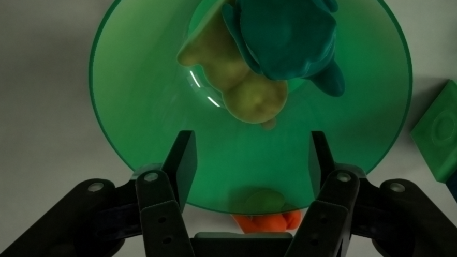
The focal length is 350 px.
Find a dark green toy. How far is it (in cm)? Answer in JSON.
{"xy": [263, 33], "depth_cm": 16.4}
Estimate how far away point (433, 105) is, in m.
0.26
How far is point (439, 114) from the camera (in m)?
0.26
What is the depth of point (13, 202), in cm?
32.6
